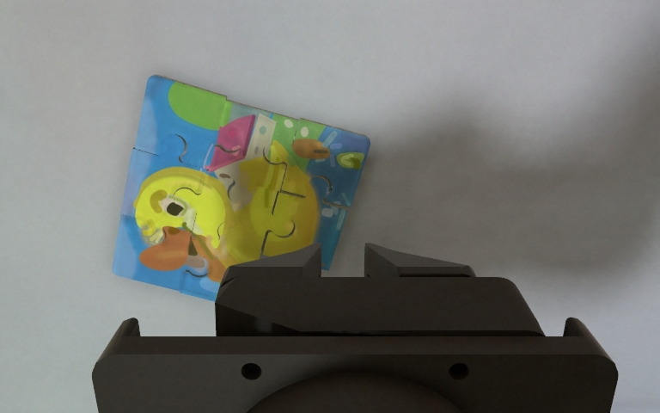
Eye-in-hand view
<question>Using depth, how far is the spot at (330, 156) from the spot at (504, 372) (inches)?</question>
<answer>5.1in</answer>
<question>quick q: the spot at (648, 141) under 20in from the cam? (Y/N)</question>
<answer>Y</answer>
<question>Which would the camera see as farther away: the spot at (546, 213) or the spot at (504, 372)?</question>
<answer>the spot at (546, 213)</answer>
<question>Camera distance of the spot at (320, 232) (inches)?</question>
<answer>9.2in</answer>
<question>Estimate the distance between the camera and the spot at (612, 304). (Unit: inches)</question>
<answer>9.9in</answer>
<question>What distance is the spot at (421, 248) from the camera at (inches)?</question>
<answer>9.4in</answer>
